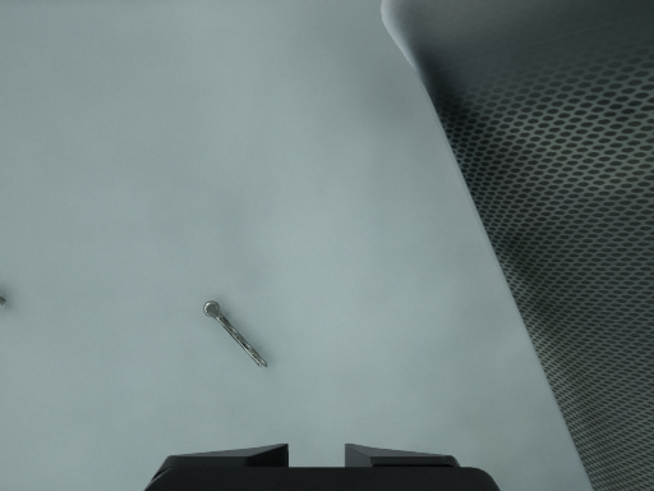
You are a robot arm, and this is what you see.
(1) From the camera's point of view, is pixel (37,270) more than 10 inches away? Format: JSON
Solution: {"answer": false}
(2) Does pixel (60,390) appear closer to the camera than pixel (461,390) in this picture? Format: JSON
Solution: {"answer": true}
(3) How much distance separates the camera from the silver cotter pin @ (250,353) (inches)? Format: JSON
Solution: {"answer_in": 9.2}
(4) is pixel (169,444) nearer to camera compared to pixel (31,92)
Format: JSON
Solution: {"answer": false}
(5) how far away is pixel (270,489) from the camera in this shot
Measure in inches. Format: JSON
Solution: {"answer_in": 4.1}
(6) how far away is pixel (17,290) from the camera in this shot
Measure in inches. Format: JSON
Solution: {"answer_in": 7.9}
